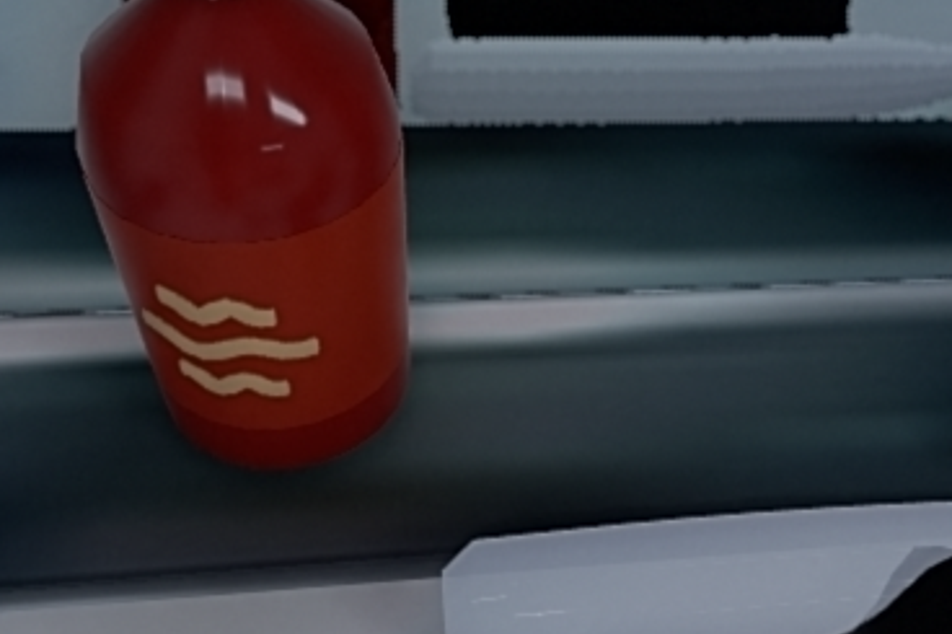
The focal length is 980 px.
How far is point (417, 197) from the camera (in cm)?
40.3
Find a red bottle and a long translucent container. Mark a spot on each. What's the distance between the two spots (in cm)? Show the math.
Red bottle: at (252, 135), depth ≈ 26.9 cm
Long translucent container: at (565, 624), depth ≈ 32.4 cm
Difference across the image ≈ 17.4 cm
Depth difference = 32.4 - 26.9 = 5.5 cm
Distance = √(difference across the image² + depth difference²) = √(17.4² + 5.5²) = 18.2 cm
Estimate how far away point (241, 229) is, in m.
0.283
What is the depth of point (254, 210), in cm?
28.1
